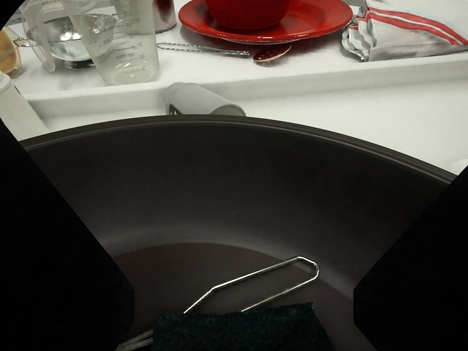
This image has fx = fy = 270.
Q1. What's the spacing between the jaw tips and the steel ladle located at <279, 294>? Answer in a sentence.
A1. From the end effector fingertips to the steel ladle located at <279, 294> it is 3.9 cm.

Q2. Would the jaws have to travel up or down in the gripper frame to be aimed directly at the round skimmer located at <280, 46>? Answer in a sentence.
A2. In the gripper's own frame, pointing straight at the round skimmer located at <280, 46> requires the gripper to move up.

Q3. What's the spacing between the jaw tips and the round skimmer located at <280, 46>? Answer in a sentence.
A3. From the end effector fingertips to the round skimmer located at <280, 46> it is 32.7 cm.

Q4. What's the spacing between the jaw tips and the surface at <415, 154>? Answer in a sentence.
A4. From the end effector fingertips to the surface at <415, 154> it is 18.0 cm.

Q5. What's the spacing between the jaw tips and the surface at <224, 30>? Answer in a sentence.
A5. From the end effector fingertips to the surface at <224, 30> it is 41.0 cm.

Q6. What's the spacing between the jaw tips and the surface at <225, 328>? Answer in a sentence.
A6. From the end effector fingertips to the surface at <225, 328> it is 1.5 cm.

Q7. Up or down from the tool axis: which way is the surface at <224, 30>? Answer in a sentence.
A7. In the gripper's frame, the vertical direction toward the surface at <224, 30> is up.

